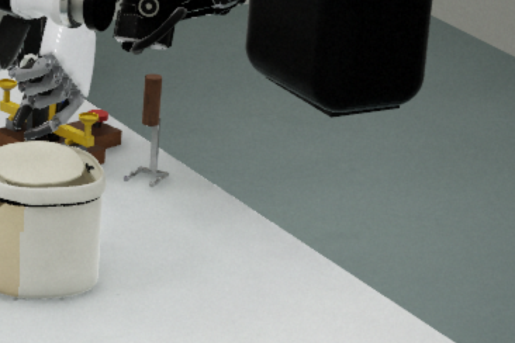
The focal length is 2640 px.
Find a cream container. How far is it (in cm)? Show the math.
Position in the image: (55, 217)
Edge pixels: (39, 297), (42, 140)
Apparent size = √((42 - 39)² + (297 - 140)²) = 157 px
Real size ≈ 17.7 cm
Depth = focal length · real size / apparent size = 2640 · 17.7 / 157 = 297.6 cm
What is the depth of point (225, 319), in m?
2.766
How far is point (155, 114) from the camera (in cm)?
308.6
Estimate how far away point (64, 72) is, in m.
2.954
